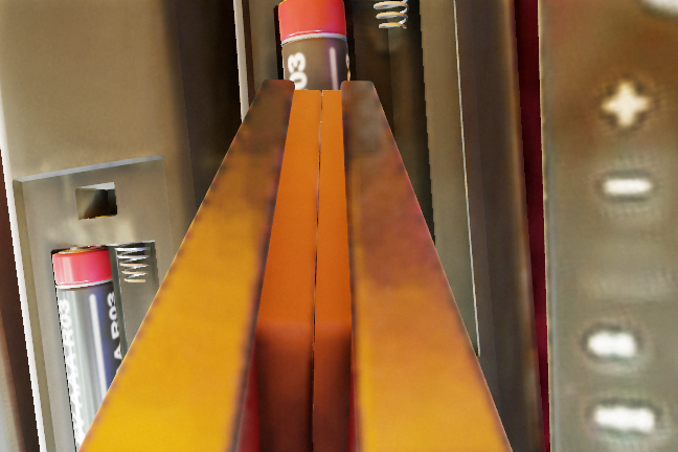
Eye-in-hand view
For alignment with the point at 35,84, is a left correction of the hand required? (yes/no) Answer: yes
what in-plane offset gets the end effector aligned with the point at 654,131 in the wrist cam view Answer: To line the gripper up with the point at 654,131, it should move 4.2 centimeters right and 0.3 centimeters up.
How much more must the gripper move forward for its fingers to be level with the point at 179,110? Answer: Along the tool axis, the point at 179,110 sits beyond the tool tip by 3.2 centimeters.
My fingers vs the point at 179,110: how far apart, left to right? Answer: In the left-right direction, the point at 179,110 is displaced from the claw by 2.3 centimeters left.
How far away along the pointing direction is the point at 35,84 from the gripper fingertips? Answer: Moving straight along its axis, the tool tip reaches the level of the point at 35,84 after 4.1 centimeters.
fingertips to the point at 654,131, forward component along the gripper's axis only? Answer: Along the tool axis, the point at 654,131 sits beyond the tool tip by 0.8 centimeters.
